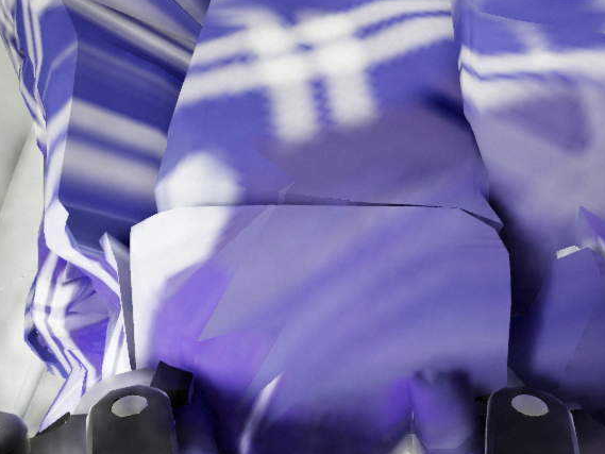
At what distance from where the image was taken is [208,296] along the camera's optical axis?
101mm

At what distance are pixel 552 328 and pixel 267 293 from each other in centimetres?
4.8

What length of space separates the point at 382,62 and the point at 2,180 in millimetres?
262

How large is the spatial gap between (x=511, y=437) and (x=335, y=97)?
2.65 inches

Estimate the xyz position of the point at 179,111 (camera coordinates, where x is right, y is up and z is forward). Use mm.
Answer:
(-23, 22, 116)

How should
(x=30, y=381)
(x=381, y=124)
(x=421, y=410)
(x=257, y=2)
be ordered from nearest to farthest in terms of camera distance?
1. (x=421, y=410)
2. (x=381, y=124)
3. (x=257, y=2)
4. (x=30, y=381)

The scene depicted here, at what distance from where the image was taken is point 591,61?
0.109 metres

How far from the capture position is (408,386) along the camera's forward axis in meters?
0.095

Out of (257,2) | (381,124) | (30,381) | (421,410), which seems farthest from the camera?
(30,381)

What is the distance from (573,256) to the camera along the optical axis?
0.106 meters

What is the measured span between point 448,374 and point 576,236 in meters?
0.037

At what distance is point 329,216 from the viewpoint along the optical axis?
103mm

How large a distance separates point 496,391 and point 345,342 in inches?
0.94

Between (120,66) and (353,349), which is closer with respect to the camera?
(353,349)

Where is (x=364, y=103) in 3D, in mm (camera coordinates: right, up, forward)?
(12, 24, 118)

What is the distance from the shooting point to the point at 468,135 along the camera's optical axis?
0.115 meters

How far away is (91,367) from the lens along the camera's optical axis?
18.1 centimetres

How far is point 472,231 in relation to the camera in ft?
0.333

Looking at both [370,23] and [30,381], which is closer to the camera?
[370,23]

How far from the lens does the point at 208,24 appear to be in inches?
5.21

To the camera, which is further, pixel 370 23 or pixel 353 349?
pixel 370 23

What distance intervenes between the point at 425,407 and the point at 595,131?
0.191 feet

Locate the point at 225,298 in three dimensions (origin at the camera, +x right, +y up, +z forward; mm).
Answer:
(-13, -12, 101)
